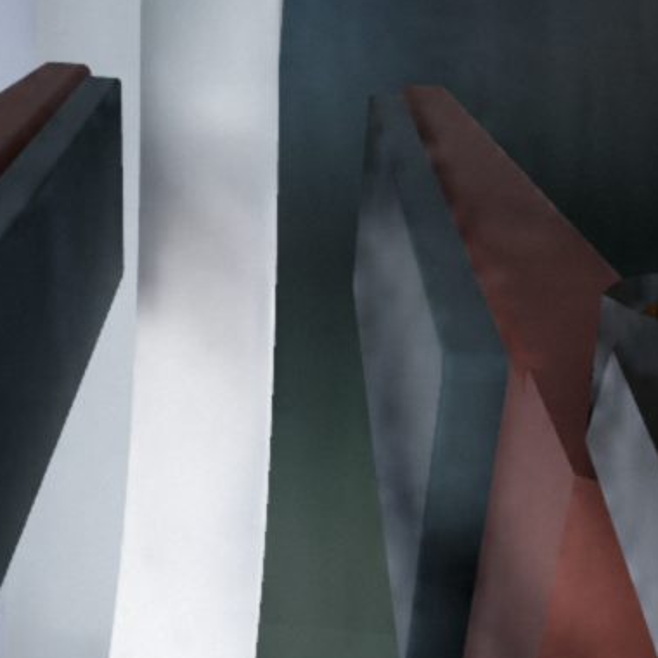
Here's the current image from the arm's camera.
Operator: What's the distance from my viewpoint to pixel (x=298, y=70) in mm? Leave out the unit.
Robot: 233
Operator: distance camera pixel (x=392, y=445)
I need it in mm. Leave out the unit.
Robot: 70
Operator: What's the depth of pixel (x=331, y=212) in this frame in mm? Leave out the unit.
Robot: 230
